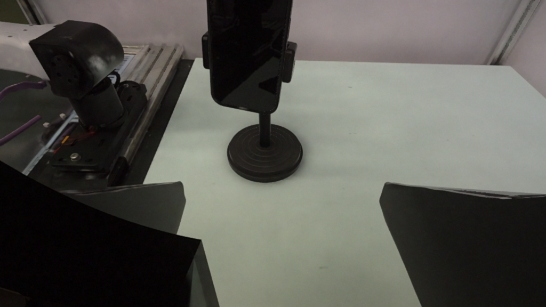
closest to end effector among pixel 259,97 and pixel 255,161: pixel 259,97
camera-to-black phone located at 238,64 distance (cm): 30
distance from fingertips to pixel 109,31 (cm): 38
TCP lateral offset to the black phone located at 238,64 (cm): left: 4
